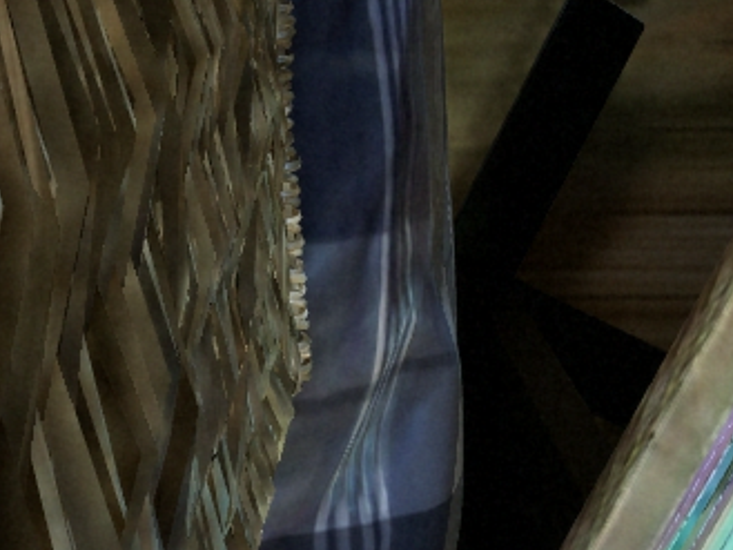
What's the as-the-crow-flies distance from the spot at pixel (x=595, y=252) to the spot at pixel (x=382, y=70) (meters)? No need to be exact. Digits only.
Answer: 0.72
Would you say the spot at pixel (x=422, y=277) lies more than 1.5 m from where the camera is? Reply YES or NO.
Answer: NO
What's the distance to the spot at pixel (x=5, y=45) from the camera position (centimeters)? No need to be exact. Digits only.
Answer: 10
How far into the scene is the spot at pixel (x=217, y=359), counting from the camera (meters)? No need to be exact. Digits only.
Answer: 0.31
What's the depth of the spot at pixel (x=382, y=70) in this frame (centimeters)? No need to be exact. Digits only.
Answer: 62
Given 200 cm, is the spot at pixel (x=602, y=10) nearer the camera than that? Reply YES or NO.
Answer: YES
